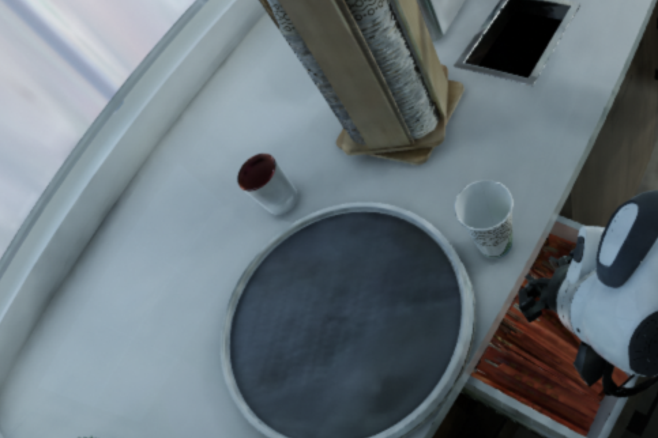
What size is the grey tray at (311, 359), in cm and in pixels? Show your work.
Actual size ≈ 45.7 cm
Opposite edges: (252, 425), (443, 235)
Size in the image = √((443 - 252)² + (425 - 235)²) = 269 px
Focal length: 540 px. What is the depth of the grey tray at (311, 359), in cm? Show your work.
Depth = focal length · actual size / size in the image = 540 · 45.7 / 269 = 91.7 cm
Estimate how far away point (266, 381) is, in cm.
92.3
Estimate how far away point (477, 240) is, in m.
0.821
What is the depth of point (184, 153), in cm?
132.2
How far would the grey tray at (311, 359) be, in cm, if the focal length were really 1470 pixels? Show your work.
Depth = focal length · actual size / size in the image = 1470 · 45.7 / 269 = 249.7 cm
